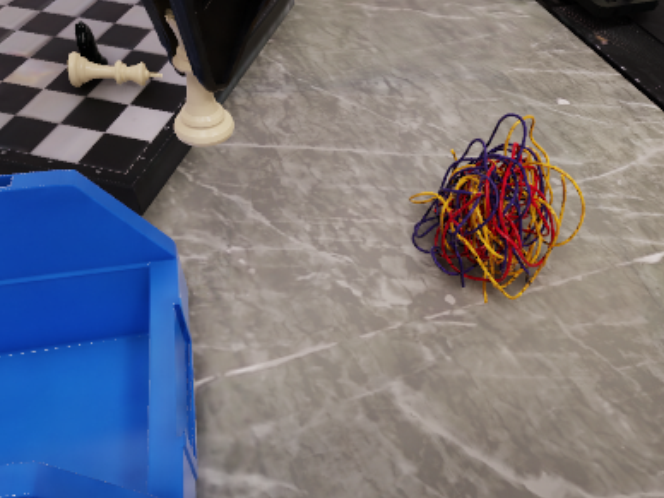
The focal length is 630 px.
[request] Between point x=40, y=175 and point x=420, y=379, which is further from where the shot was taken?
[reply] point x=420, y=379
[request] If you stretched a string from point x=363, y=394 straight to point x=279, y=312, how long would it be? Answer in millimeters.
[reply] 73 millimetres
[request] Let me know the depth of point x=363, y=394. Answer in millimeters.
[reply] 334 millimetres
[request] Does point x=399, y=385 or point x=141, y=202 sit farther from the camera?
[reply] point x=141, y=202
